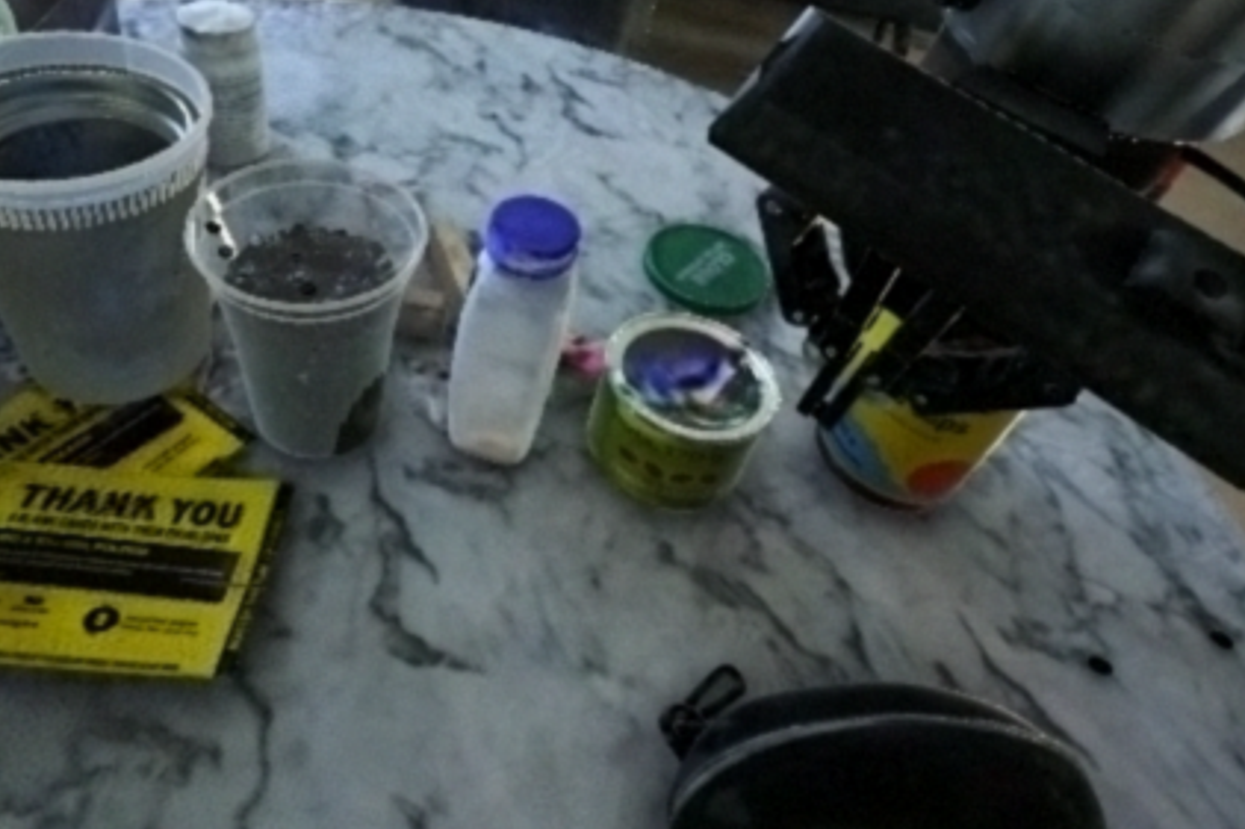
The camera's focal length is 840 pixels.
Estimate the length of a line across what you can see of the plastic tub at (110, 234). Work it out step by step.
Actual span ≈ 15.9 cm
Edge pixels: (47, 33), (47, 389)
Span in pixels = 389 − 33 = 356 px
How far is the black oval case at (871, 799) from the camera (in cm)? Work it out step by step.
Actual span ≈ 14.9 cm
Edge pixels: (673, 780), (1106, 823)
Span in pixels = √((1106 − 673)² + (823 − 780)²) = 435 px
Distance = focal length × actual span ÷ span in pixels = 840 × 14.9 ÷ 435 = 28.8 cm
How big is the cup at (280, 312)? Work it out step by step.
Actual span ≈ 12.2 cm
Edge pixels: (250, 408), (329, 159)
Span in pixels = √((329 − 250)² + (408 − 159)²) = 261 px
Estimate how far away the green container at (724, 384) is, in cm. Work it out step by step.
Actual span ≈ 10.3 cm
Edge pixels: (625, 495), (721, 324)
Span in pixels = √((721 − 625)² + (495 − 324)²) = 196 px
Distance = focal length × actual span ÷ span in pixels = 840 × 10.3 ÷ 196 = 44.1 cm
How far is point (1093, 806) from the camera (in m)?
0.294
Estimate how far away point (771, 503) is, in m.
0.441
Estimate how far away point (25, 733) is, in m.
0.312
